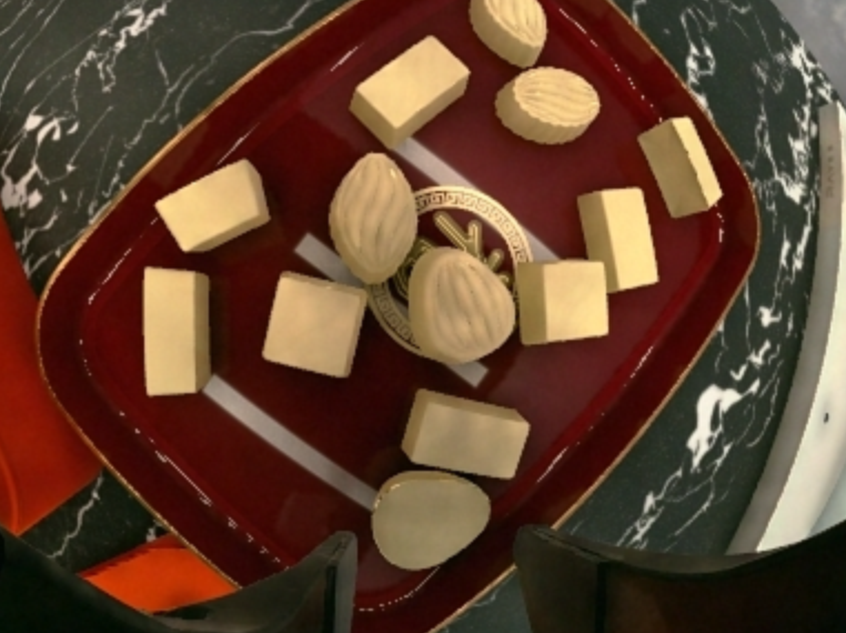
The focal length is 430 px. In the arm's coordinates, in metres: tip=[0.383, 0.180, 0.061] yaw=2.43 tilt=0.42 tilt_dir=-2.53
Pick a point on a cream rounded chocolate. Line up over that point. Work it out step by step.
Cream rounded chocolate: at (445, 523)
Spot straight below the gripper: (431, 501)
Offset right in the image ≈ 0.004 m
Offset up in the image ≈ -0.008 m
Image right, in the arm's axes = (cos(yaw), sin(yaw)) = (cos(2.43), sin(2.43)) = (-0.757, 0.653)
Image up, in the arm's axes = (-sin(yaw), cos(yaw)) = (-0.653, -0.757)
Move = offset right × image right + offset up × image up = 0.004 × (-0.757, 0.653) + (-0.008) × (-0.653, -0.757) = (0.002, 0.009) m
New position = tip + move = (0.383, 0.180) + (0.002, 0.009) = (0.385, 0.189) m
Length of the move = √(0.002² + 0.009²) = 0.009 m
Lined up before moving (within 0.02 m)? 0.009 < 0.02, so yes
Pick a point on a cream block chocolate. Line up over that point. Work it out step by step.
Cream block chocolate: at (573, 292)
Spot straight below the gripper: (431, 501)
Offset right in the image ≈ 0.043 m
Offset up in the image ≈ 0.062 m
Image right, in the arm's axes = (cos(yaw), sin(yaw)) = (cos(2.43), sin(2.43)) = (-0.757, 0.653)
Image up, in the arm's axes = (-sin(yaw), cos(yaw)) = (-0.653, -0.757)
Move = offset right × image right + offset up × image up = 0.043 × (-0.757, 0.653) + 0.062 × (-0.653, -0.757) = (-0.073, -0.019) m
New position = tip + move = (0.383, 0.180) + (-0.073, -0.019) = (0.310, 0.161) m
Length of the move = √((-0.073)² + (-0.019)²) = 0.075 m
Lined up before moving (within 0.02 m)? 0.075 ≥ 0.02, so no
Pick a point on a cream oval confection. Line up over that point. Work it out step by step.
Cream oval confection: at (380, 201)
Spot straight below the gripper: (431, 501)
Offset right in the image ≈ -0.015 m
Offset up in the image ≈ 0.086 m
Image right, in the arm's axes = (cos(yaw), sin(yaw)) = (cos(2.43), sin(2.43)) = (-0.757, 0.653)
Image up, in the arm's axes = (-sin(yaw), cos(yaw)) = (-0.653, -0.757)
Move = offset right × image right + offset up × image up = -0.015 × (-0.757, 0.653) + 0.086 × (-0.653, -0.757) = (-0.045, -0.075) m
New position = tip + move = (0.383, 0.180) + (-0.045, -0.075) = (0.338, 0.105) m
Length of the move = √((-0.045)² + (-0.075)²) = 0.087 m
Lined up before moving (within 0.02 m)? 0.087 ≥ 0.02, so no
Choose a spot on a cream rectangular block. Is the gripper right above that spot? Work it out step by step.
Cream rectangular block: at (418, 92)
Spot straight below the gripper: (431, 501)
Offset right in the image ≈ -0.003 m
Offset up in the image ≈ 0.121 m
Image right, in the arm's axes = (cos(yaw), sin(yaw)) = (cos(2.43), sin(2.43)) = (-0.757, 0.653)
Image up, in the arm's axes = (-sin(yaw), cos(yaw)) = (-0.653, -0.757)
Move = offset right × image right + offset up × image up = -0.003 × (-0.757, 0.653) + 0.121 × (-0.653, -0.757) = (-0.077, -0.094) m
New position = tip + move = (0.383, 0.180) + (-0.077, -0.094) = (0.306, 0.086) m
Length of the move = √((-0.077)² + (-0.094)²) = 0.122 m
Lined up (within 0.02 m)? 0.122 ≥ 0.02, so no
